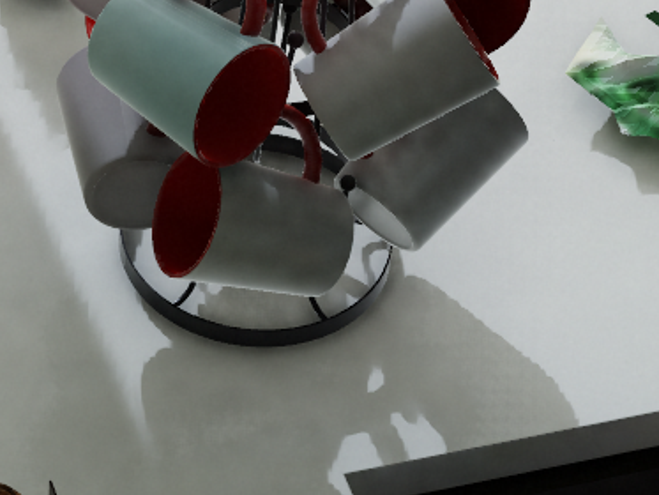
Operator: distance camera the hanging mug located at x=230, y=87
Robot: 289 cm.
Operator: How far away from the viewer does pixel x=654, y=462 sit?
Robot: 306 cm.
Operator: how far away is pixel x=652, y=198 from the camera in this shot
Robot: 317 cm.
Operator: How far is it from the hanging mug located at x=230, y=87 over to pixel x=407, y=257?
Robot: 27 cm.
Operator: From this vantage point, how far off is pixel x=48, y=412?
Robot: 299 cm.
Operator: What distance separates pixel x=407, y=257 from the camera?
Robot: 311 cm.
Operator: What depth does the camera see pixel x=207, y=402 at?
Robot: 301 cm.
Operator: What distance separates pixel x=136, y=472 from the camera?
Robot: 296 cm.
